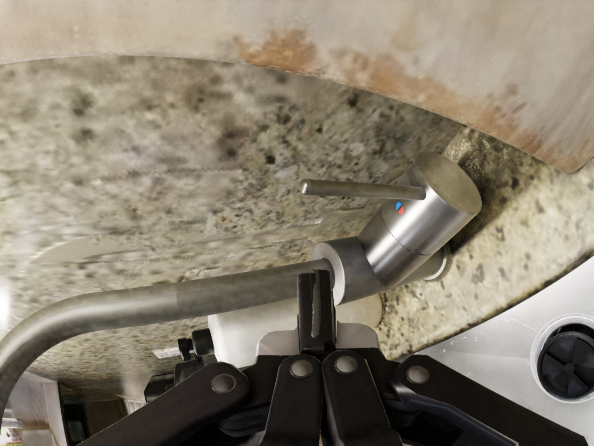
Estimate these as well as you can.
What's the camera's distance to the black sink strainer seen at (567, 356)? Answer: Approx. 8.3 inches
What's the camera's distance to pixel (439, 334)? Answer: Approx. 9.1 inches
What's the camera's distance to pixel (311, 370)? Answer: Approx. 2.6 inches
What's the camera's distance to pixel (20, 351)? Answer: Approx. 3.8 inches
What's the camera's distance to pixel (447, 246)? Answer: Approx. 8.5 inches
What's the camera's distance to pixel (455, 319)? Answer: Approx. 8.5 inches
